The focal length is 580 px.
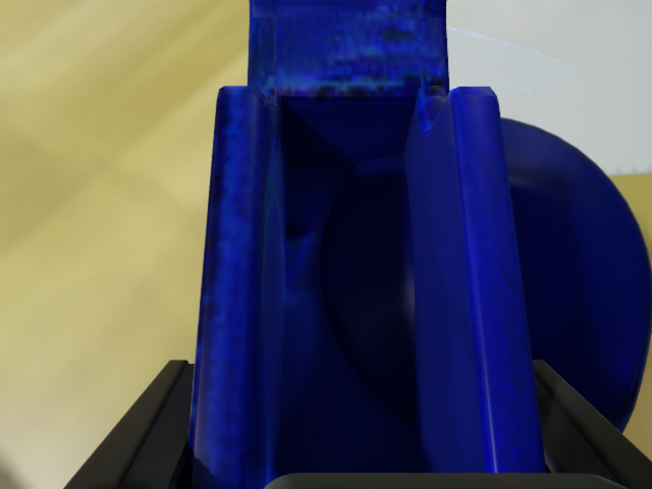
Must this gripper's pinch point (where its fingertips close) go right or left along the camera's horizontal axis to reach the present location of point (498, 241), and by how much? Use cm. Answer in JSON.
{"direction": "right", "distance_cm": 2.8}

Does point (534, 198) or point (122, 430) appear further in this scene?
point (534, 198)

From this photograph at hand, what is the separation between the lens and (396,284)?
0.19 metres

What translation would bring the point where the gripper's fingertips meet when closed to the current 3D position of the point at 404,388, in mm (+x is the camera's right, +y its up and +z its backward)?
(18, -10, -38)

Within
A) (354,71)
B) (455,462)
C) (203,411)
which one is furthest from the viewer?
(354,71)

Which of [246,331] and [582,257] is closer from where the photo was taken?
[246,331]

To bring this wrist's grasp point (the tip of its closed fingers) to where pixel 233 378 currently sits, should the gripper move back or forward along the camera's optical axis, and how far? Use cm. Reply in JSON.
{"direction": "back", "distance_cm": 4.0}

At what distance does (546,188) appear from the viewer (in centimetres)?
20.1

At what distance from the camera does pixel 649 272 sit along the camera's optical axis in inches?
8.08

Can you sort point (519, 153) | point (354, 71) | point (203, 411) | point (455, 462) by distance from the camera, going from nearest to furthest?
1. point (203, 411)
2. point (455, 462)
3. point (354, 71)
4. point (519, 153)

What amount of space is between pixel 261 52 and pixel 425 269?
87 millimetres

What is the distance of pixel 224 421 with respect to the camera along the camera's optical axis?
0.11 meters

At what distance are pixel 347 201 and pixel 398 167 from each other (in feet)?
0.07

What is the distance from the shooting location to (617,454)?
100mm

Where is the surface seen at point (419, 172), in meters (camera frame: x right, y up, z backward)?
(0.029, 0.022, -0.179)

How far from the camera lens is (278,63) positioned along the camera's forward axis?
0.19 meters

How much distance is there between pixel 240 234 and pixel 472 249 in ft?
0.16

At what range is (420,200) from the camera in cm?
17.7

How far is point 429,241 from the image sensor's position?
16.1cm

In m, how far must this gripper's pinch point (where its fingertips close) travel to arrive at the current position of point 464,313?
0.04

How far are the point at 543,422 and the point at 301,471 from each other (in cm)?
9.3

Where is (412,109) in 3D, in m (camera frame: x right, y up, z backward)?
(0.028, 0.044, -0.189)

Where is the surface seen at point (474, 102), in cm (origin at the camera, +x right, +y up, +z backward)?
(3.4, 3.2, -13.1)

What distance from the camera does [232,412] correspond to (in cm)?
10.6

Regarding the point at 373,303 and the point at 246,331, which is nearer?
the point at 246,331

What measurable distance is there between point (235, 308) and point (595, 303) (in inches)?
5.16

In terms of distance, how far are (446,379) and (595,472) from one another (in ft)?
0.15
